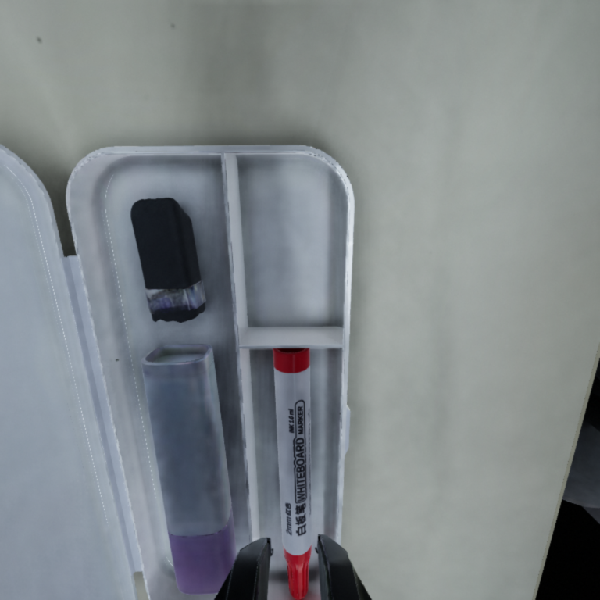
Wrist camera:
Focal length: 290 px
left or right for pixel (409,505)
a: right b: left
a
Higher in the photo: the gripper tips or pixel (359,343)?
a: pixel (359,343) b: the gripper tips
a
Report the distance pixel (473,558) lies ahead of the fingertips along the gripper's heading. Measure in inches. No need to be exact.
2 inches
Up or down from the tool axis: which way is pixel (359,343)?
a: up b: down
a
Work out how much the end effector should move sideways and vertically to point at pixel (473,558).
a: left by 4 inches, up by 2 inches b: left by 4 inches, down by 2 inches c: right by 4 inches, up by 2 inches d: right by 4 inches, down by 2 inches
d
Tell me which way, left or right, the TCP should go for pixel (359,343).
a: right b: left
a
